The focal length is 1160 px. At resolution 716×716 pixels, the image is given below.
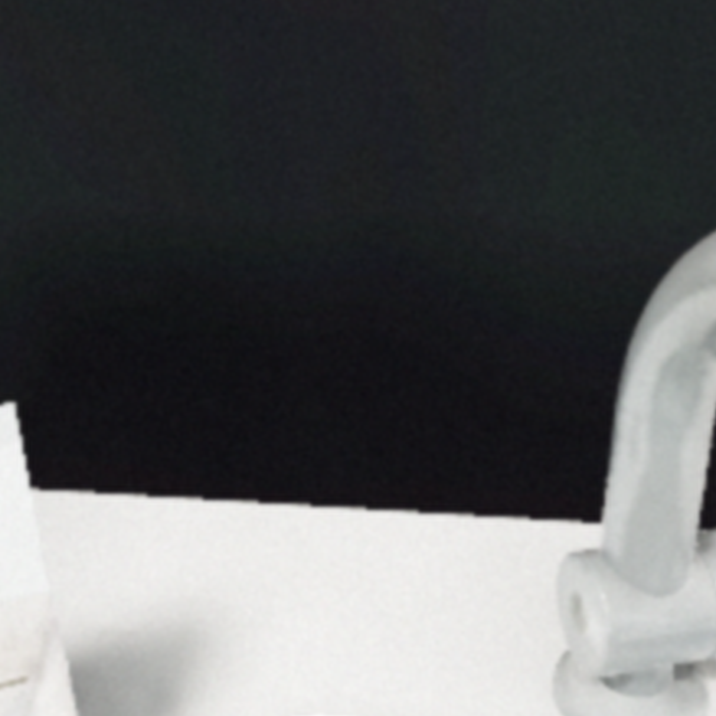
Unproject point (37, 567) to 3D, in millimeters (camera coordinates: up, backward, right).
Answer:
(-42, -231, -65)

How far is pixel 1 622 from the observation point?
23.1cm

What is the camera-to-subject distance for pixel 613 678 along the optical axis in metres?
0.293

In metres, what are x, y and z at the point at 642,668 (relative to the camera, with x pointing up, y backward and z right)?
(-0.074, -0.283, 0.067)

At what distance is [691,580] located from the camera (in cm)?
28.0

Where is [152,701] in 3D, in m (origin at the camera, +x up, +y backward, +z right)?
(-0.090, -0.304, -0.054)

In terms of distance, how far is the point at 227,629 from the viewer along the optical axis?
328 mm

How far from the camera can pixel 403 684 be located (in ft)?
1.011

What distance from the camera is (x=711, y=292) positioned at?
0.727 ft

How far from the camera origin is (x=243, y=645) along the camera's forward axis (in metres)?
0.322

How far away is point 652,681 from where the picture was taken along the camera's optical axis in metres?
0.290

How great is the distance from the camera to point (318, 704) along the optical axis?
0.302 meters
